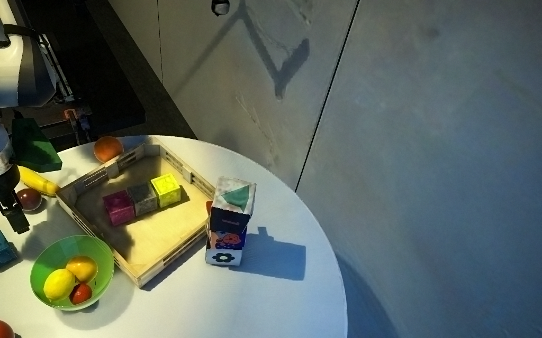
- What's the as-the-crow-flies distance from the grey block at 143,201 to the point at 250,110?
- 98 cm.
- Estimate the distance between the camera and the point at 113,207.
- 94 cm.
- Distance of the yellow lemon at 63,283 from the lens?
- 79 cm.
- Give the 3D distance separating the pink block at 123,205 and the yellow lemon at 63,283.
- 21 cm.
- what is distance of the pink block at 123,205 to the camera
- 94 cm.
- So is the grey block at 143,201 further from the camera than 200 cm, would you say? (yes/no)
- No.
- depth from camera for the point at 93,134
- 123 cm.
